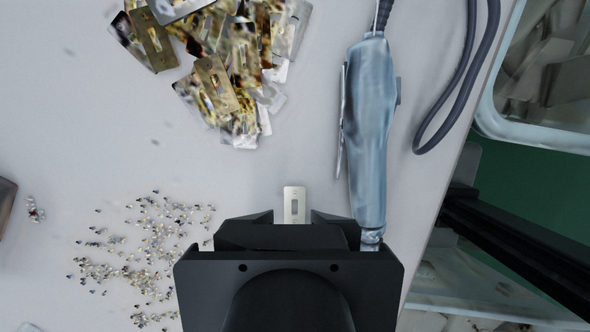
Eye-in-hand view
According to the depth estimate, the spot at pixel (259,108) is 7.3 inches from the camera.
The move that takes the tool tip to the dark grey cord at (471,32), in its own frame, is 6.1 inches to the right, 6.5 inches up and 0.7 inches forward.
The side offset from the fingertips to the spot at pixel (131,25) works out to 5.4 inches to the left.
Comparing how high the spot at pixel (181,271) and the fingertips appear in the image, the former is lower.
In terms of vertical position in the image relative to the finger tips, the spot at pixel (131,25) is further up.
